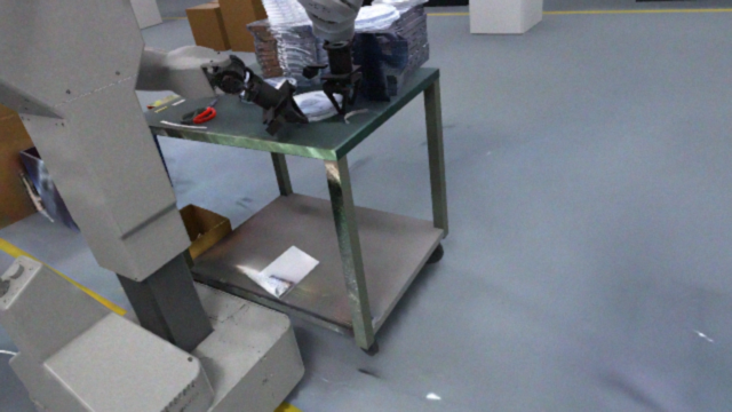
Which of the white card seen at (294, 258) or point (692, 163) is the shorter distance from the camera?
Comparing how far the white card seen at (294, 258) and point (692, 163) are from the camera, the nearer is the white card seen at (294, 258).

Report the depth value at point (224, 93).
Looking through the camera, point (224, 93) is about 117 centimetres away.

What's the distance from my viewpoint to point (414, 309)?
The depth at point (414, 309) is 168 centimetres.

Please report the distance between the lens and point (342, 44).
Relative to the camera, point (342, 44) sits at a depth of 124 centimetres.

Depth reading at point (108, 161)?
The estimated depth of point (108, 161) from the camera is 101 centimetres.

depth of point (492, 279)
The photo places point (492, 279) at a depth of 175 centimetres.

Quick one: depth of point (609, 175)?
The distance from the camera to point (609, 175) is 222 centimetres.

